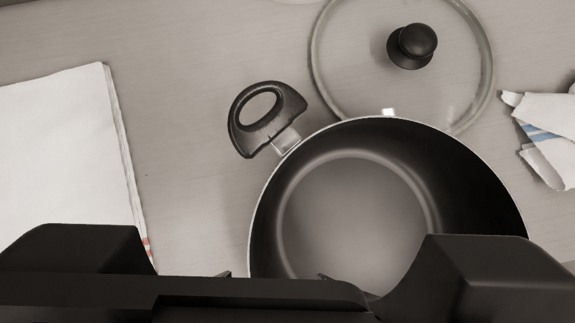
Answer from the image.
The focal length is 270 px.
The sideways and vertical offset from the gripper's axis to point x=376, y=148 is 12.9cm to the right and 1.6cm down.
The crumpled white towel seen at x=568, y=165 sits 31.4cm from the camera.
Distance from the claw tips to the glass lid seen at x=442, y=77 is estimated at 31.9cm.
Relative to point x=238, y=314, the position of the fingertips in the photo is higher.
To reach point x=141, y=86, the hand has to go left.
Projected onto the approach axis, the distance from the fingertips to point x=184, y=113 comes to 23.2cm.
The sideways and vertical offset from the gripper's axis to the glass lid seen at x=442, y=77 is 21.0cm to the right and 6.9cm up.
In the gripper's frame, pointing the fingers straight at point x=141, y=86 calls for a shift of 18.3cm to the left and 5.3cm up.
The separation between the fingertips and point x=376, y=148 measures 24.1cm.
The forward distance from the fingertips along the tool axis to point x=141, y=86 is 25.1cm.
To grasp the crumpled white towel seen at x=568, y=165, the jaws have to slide right.
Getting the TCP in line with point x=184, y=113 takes 12.2cm to the left and 2.0cm up.
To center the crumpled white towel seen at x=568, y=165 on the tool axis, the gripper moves 34.4cm to the right and 2.3cm down.
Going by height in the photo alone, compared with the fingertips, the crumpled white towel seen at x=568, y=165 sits higher.
